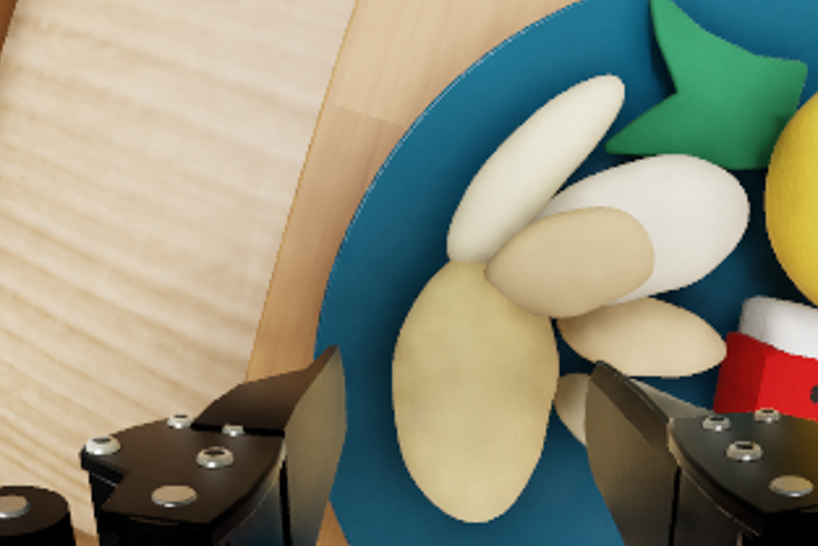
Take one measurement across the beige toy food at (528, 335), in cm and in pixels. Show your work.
Real span ≈ 11.0 cm
Edges: (405, 459), (705, 159)
Apparent span = √((705 - 405)² + (459 - 159)²) = 424 px
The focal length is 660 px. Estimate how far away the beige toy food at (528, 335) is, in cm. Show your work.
Depth = focal length · real span / apparent span = 660 · 11.0 / 424 = 17.1 cm
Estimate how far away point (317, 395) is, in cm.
11.2
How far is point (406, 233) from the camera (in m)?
0.18
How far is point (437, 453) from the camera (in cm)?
15.5
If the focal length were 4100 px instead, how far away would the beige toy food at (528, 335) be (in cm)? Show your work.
Depth = focal length · real span / apparent span = 4100 · 11.0 / 424 = 106.4 cm
